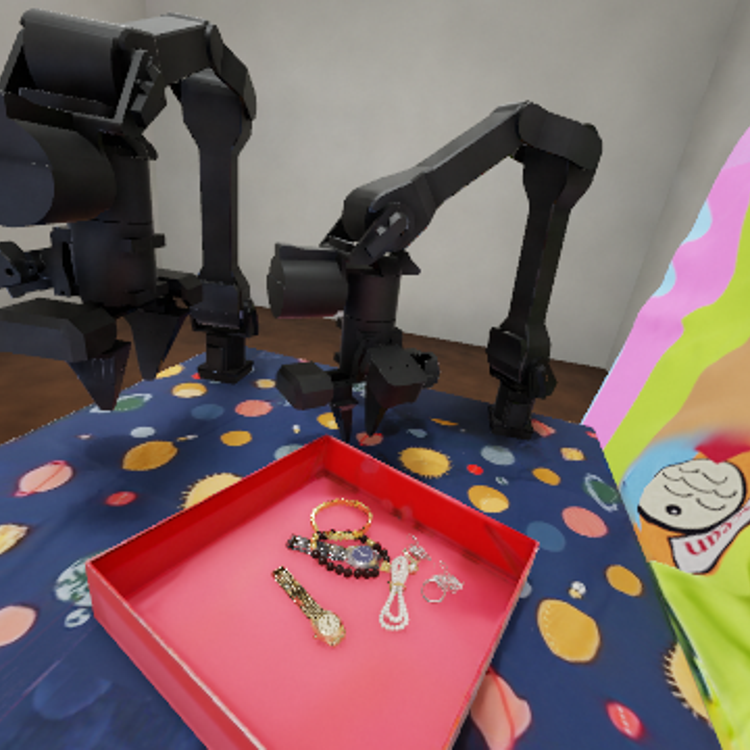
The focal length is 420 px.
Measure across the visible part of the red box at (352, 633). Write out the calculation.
Physical size ≈ 26.2 cm
Endpoints: (144, 529), (475, 695)
Size in the image = sqrt((475 - 144)^2 + (695 - 529)^2) = 370 px
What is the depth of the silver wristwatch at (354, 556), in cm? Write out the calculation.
Physical size ≈ 5.2 cm
Endpoints: (321, 554), (380, 558)
Size in the image = sqrt((380 - 321)^2 + (558 - 554)^2) = 59 px
Distance from the camera = focal length * physical size / size in the image = 420 * 5.2 / 59 = 37.0 cm
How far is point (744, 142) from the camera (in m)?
0.69
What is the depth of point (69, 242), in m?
0.31
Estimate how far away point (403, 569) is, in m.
0.35
